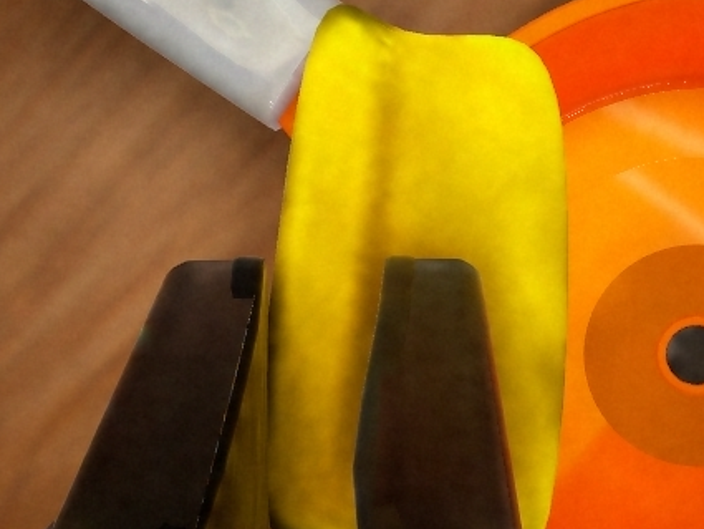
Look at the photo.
<question>In three-dimensional space, how far apart are the spot at [144, 256] and the spot at [643, 72]? (Unit: centimetres)</question>
<answer>7.6 cm</answer>
<question>How far back from the lens is the spot at [144, 256]? (Unit: centimetres)</question>
<answer>15.7 cm</answer>
<question>5.8 cm: is the spot at [588, 304] farther than that from the camera? Return a boolean.</question>
<answer>true</answer>
<question>Please tell me the depth of the spot at [95, 388] as seen from the camera. (Unit: centimetres)</question>
<answer>15.8 cm</answer>
<question>Given 3.3 cm, is the spot at [267, 408] nearer the camera than that? Return a boolean.</question>
<answer>false</answer>
